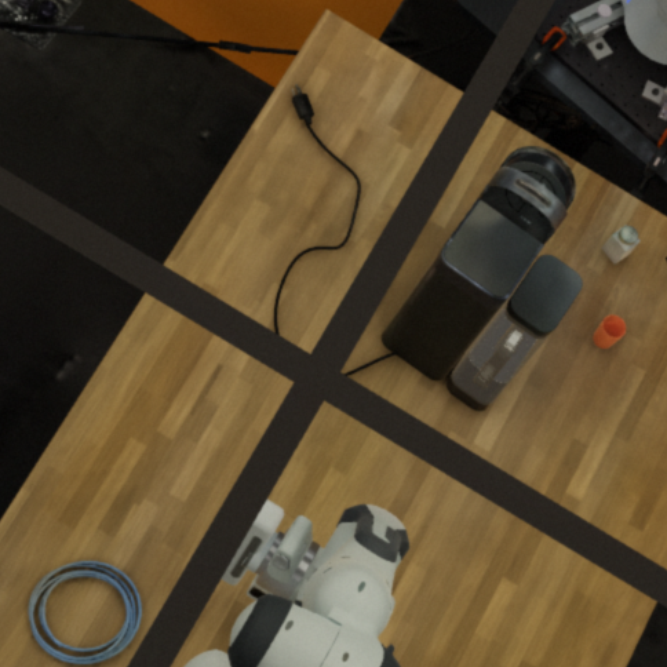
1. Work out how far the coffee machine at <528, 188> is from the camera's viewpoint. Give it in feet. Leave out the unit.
13.4
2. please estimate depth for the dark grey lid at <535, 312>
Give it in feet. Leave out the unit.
13.6
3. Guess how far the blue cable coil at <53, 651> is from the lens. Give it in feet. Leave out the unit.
13.3
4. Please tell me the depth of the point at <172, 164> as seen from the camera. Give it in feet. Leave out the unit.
17.4
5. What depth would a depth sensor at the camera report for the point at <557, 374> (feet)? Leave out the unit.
14.7
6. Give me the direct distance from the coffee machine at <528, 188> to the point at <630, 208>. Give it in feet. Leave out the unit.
1.9
